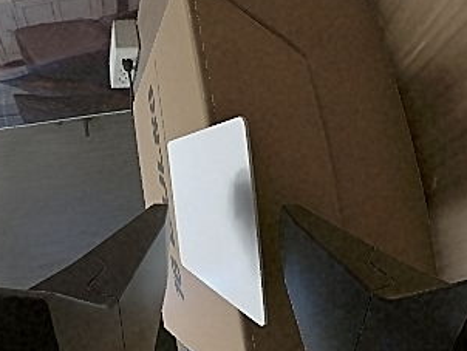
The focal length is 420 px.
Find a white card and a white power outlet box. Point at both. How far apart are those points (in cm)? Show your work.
White card: at (218, 192), depth: about 12.5 cm
White power outlet box: at (122, 40), depth: about 74.6 cm
Offset across the image: about 26.2 cm
Depth offset = 74.6 - 12.5 = 62.1 cm
Straight-line distance = sqrt(offset across the image^2 + depth offset^2) = sqrt(26.2^2 + 62.1^2) = 67.4 cm
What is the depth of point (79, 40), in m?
0.804
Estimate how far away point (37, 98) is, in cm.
93.8
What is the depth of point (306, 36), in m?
0.153
